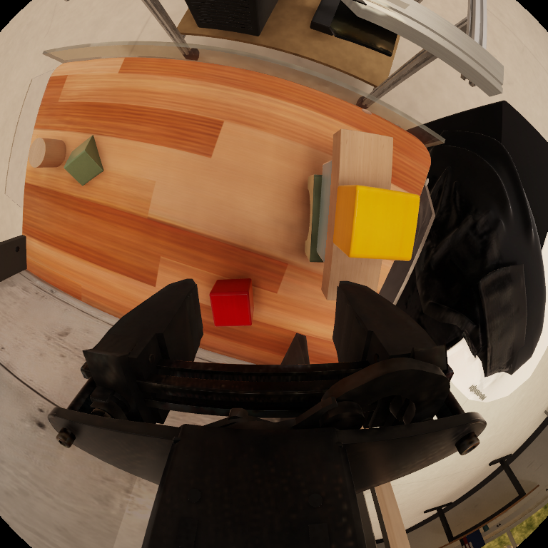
<question>Pick the farther one: the natural wood cylinder at (53, 150) or the yellow block at (367, 235).</question>
<answer>The natural wood cylinder is further away.</answer>
<question>How far into the scene is the green wooden roof block at (87, 168), counting from the camera (cm)? Round it.</question>
<answer>Roughly 16 cm.</answer>
<question>Distance of the surface at (233, 313) from the lens (cm)? Round it.</question>
<answer>I'd say 19 cm.</answer>
